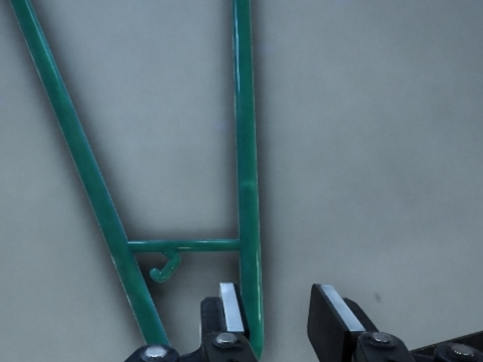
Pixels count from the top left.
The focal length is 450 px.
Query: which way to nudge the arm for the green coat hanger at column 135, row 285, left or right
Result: Left.
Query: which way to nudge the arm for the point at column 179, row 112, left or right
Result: Left.
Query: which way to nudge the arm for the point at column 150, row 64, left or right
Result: Left.
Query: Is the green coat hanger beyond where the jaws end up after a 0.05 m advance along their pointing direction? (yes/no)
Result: No.
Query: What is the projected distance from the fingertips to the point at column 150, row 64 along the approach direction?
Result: 0.086 m.
